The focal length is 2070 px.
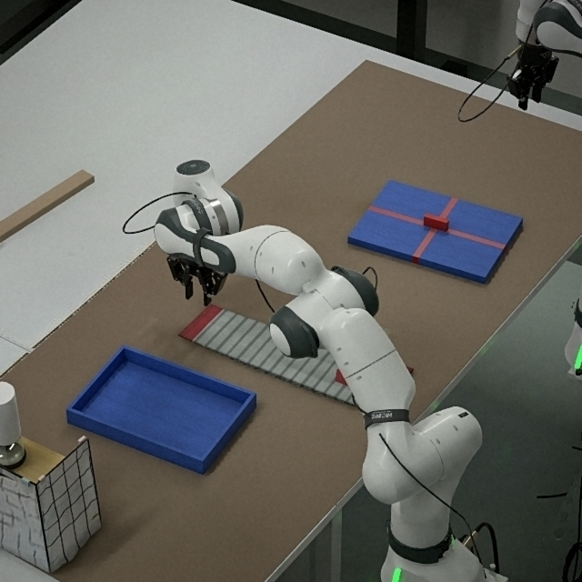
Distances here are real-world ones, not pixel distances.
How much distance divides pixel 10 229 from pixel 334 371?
2.813ft

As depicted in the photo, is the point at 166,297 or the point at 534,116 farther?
the point at 534,116

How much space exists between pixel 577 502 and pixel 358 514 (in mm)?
538

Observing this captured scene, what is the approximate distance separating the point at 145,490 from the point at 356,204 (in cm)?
101.1

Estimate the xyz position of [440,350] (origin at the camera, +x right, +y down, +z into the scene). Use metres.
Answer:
(0.316, 0.126, 4.380)

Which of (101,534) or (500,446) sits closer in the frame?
(101,534)

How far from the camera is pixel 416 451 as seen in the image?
3.772m

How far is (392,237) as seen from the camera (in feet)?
15.211

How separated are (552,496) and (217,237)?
4.563 feet

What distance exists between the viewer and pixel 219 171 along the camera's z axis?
486.1 cm

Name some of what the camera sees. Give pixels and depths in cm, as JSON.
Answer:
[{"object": "lid", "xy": [404, 230], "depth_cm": 465.6}, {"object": "grid-patterned enclosure", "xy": [52, 496], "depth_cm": 380.6}, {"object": "box", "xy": [152, 386], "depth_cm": 429.0}]

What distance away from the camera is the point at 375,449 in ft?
12.403

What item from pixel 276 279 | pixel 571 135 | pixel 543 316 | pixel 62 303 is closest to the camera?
pixel 276 279

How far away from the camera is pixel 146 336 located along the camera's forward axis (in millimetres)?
4414

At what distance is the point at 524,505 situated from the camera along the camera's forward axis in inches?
196.90

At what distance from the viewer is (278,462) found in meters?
4.127

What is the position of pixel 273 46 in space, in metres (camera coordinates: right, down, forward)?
(-0.045, -0.619, 5.260)

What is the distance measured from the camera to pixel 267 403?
4257 mm
